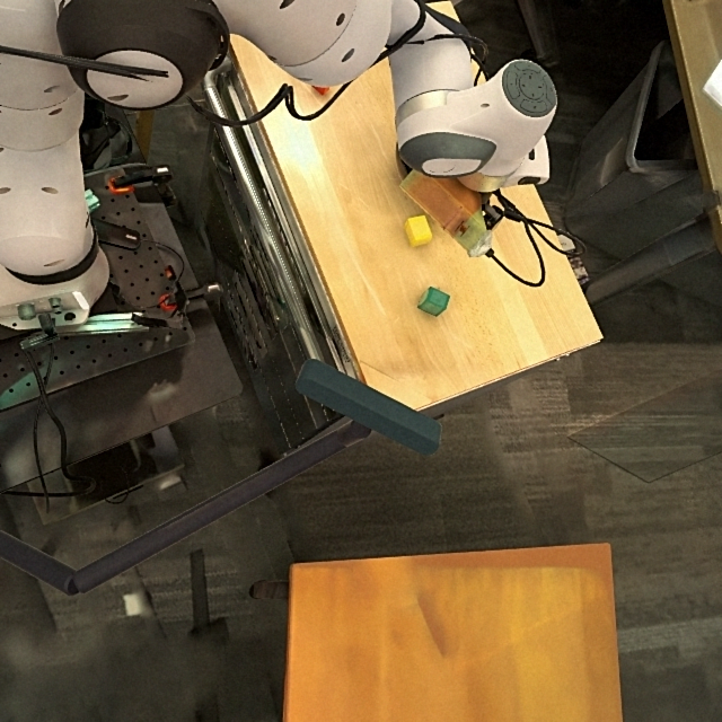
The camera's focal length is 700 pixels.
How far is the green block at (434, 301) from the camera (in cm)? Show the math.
Physical size: about 4.8 cm
Edges: (421, 295), (446, 308)
Size in the image = sqrt((446 - 421)^2 + (308 - 295)^2) = 28 px
Depth = focal length * physical size / size in the image = 700 * 4.8 / 28 = 120.0 cm
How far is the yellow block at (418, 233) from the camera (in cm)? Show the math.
Physical size: about 4.9 cm
Edges: (413, 217), (423, 244)
Size in the image = sqrt((423 - 413)^2 + (244 - 217)^2) = 29 px
Depth = focal length * physical size / size in the image = 700 * 4.9 / 29 = 118.3 cm
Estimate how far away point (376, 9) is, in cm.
60.2
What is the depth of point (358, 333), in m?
1.105
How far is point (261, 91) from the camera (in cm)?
116.6
